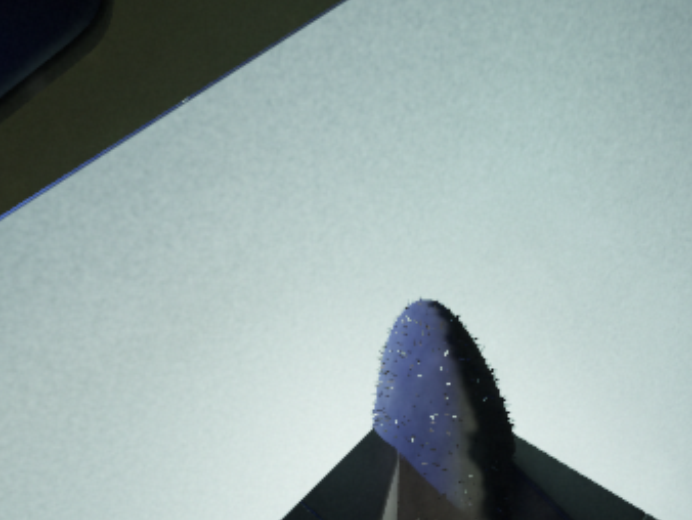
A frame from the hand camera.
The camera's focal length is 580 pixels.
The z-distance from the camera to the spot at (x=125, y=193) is 24.1 centimeters.
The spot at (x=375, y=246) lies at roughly 28.6 centimeters from the camera.
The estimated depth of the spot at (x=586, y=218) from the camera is 32.7 centimeters.
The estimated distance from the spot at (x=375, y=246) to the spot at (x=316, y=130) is 6.3 centimeters.
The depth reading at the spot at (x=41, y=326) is 24.1 centimeters.
